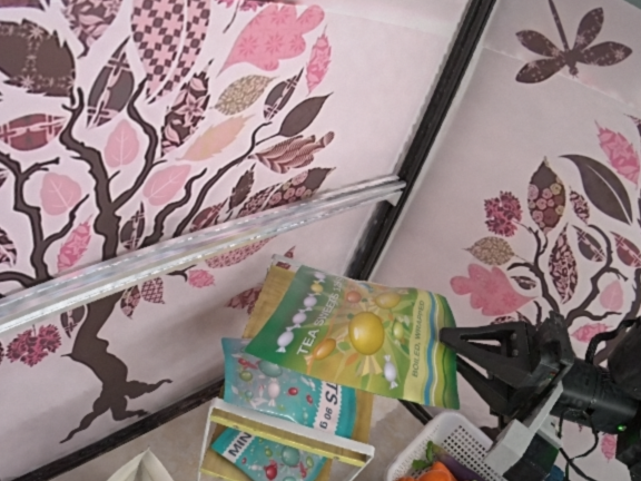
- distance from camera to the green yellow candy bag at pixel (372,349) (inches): 12
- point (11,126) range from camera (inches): 13
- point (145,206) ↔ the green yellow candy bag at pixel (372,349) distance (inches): 13
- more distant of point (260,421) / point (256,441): point (256,441)
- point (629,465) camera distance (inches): 11
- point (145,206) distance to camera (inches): 20
